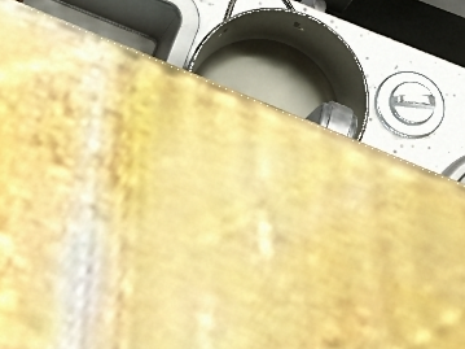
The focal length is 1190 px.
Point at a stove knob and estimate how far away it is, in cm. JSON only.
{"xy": [412, 104], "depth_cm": 89.8}
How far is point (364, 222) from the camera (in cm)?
46.3
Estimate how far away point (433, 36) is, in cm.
150.0
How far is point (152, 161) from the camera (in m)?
0.467
